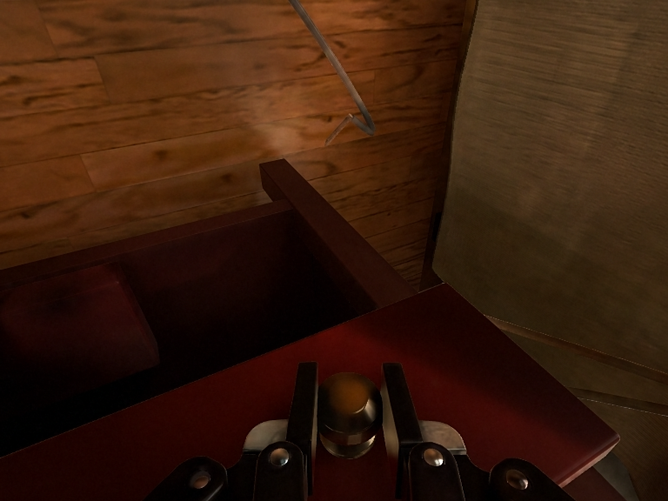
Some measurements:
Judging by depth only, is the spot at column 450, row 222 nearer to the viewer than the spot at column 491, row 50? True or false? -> false
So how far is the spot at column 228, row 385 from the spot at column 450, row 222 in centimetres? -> about 62.3 centimeters
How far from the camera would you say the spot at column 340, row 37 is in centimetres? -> about 52.3 centimeters
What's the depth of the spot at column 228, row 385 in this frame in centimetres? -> about 16.3 centimeters
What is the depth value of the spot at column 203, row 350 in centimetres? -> about 52.0 centimeters
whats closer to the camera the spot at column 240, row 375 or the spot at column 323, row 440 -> the spot at column 323, row 440
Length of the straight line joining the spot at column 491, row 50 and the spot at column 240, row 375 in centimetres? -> about 54.9 centimeters
